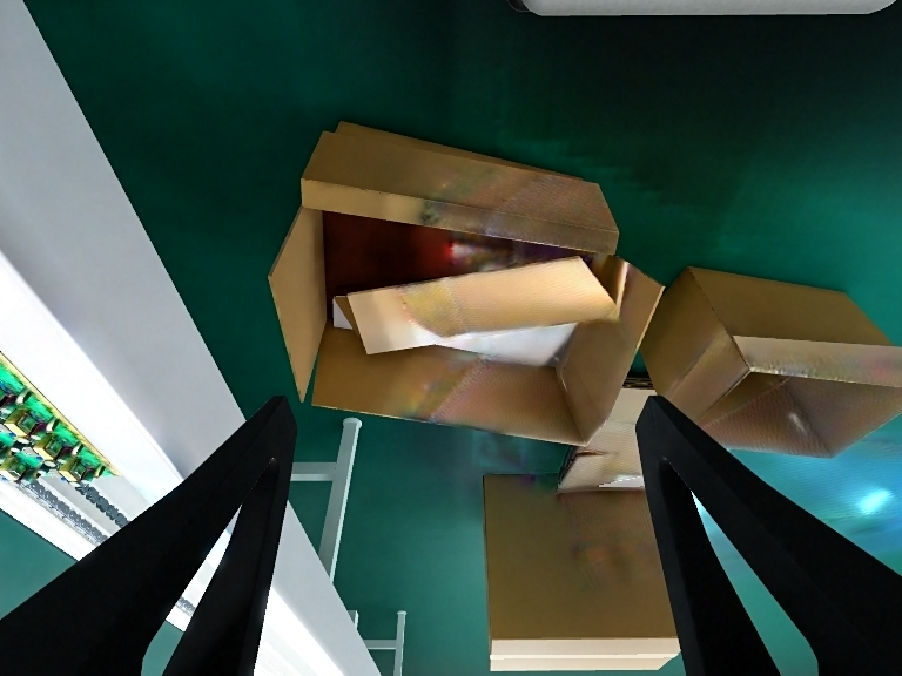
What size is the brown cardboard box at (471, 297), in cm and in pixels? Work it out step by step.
Actual size ≈ 50.5 cm
Edges: (279, 251), (642, 338)
Apparent size = √((642 − 279)² + (338 − 251)²) = 373 px
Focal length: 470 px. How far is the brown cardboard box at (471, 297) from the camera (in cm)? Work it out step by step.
Depth = focal length × actual size ÷ apparent size = 470 × 50.5 ÷ 373 = 63.6 cm
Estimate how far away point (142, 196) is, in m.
0.94
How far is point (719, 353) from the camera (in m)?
0.91
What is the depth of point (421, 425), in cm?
149.1
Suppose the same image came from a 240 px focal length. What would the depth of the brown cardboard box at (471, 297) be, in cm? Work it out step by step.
Depth = focal length × actual size ÷ apparent size = 240 × 50.5 ÷ 373 = 32.5 cm
